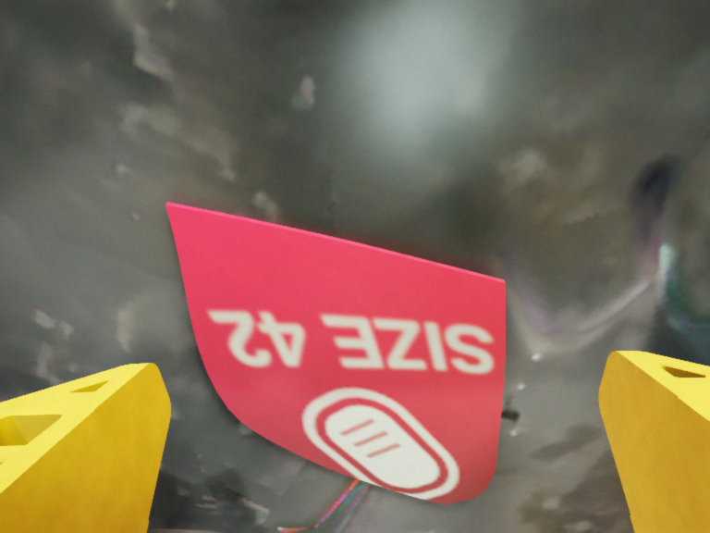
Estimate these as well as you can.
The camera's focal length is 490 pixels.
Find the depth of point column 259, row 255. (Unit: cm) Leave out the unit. 10.1
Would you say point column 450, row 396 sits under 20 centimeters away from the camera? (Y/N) Y.
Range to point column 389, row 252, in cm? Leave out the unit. 10.1
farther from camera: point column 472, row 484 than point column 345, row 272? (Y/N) Y.
